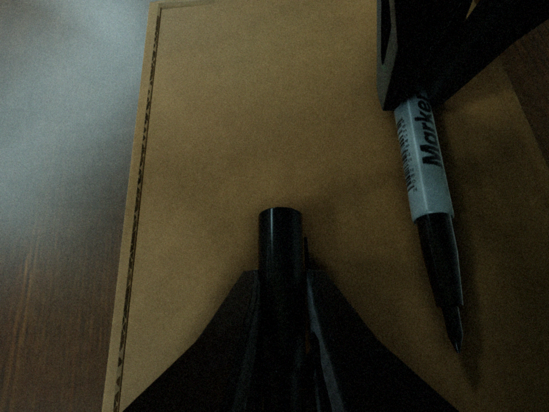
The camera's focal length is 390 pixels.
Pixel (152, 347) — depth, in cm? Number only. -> 10.4
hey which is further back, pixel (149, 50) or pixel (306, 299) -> pixel (149, 50)
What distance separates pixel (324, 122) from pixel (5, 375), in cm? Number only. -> 20.0
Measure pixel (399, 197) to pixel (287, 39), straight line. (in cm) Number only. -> 7.9
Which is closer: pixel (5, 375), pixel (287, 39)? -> pixel (287, 39)
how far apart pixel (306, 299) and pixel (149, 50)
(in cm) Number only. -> 11.8
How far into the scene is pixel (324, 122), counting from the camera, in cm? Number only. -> 13.5
